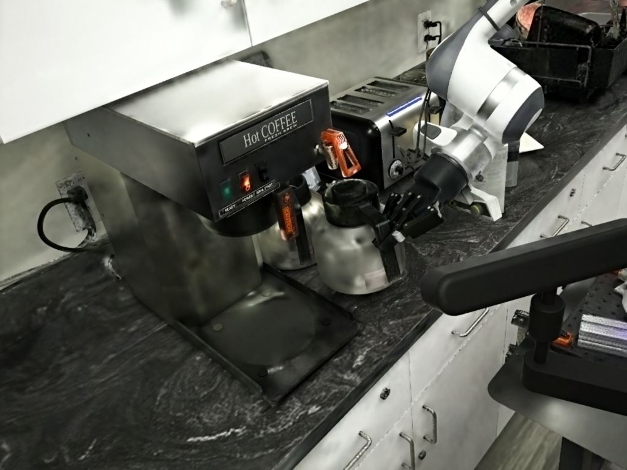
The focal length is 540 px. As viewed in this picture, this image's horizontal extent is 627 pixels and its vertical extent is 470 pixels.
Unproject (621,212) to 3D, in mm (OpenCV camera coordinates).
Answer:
(1061, -79, 1879)

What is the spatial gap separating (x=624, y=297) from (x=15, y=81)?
3.387 ft

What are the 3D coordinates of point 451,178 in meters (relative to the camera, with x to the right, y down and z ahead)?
(0.218, -0.089, 0.859)

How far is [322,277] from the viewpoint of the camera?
1.004 metres

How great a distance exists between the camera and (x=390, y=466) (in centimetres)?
107.7

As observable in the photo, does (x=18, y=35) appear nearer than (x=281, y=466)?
Yes

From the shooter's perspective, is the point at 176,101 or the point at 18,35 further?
the point at 176,101

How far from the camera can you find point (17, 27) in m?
0.615

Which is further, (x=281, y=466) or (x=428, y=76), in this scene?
(x=428, y=76)

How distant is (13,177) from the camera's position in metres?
0.968

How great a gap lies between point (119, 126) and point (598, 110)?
53.82 inches

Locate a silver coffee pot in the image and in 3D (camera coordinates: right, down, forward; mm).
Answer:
(344,261), at (53, 46, 930)

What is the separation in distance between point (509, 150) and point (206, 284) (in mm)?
736

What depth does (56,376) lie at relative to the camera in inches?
37.58

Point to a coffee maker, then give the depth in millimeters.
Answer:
(208, 200), 644 millimeters

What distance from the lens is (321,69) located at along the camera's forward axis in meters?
1.451

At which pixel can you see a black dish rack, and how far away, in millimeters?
(551, 67), 1605 millimeters

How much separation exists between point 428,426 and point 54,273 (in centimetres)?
82.9

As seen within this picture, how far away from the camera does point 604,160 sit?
4.997 feet

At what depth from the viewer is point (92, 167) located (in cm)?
89.6
